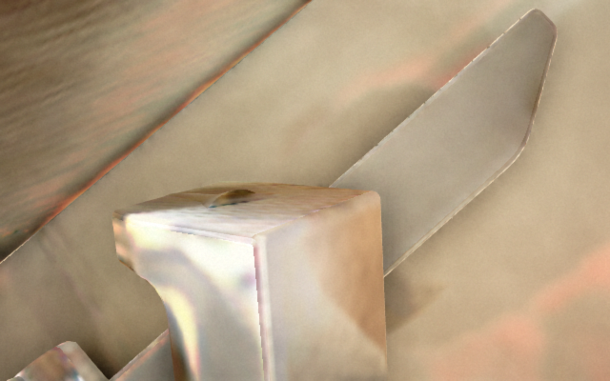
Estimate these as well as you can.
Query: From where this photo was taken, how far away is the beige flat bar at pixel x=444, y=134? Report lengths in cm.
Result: around 11.4 cm
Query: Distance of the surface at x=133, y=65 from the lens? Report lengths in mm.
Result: around 127 mm
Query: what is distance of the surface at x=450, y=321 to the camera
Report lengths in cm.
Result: around 13.7 cm
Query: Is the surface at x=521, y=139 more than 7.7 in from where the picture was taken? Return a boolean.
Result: false
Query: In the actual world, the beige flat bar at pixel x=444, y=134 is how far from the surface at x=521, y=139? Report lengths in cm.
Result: around 1.3 cm
